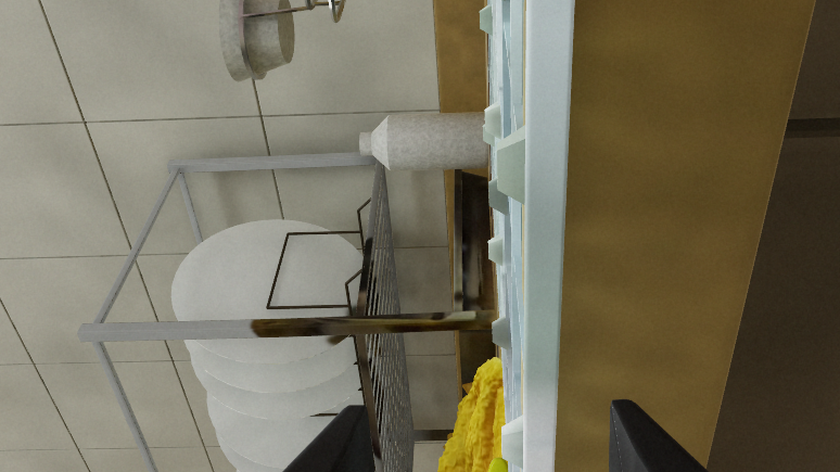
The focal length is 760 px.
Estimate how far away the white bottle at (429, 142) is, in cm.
76.0
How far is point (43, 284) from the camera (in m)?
0.986
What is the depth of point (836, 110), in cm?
16.7
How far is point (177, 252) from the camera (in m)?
0.952
